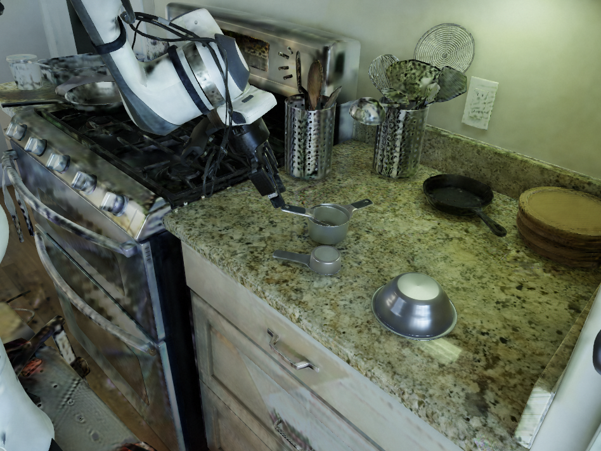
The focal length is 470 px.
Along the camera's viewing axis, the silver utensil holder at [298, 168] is 112.9 cm out.
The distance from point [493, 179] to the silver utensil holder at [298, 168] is 47.1 cm.
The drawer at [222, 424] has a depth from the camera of 127.1 cm.
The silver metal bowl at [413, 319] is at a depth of 71.6 cm.
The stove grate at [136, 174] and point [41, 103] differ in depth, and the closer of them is the stove grate at [136, 174].
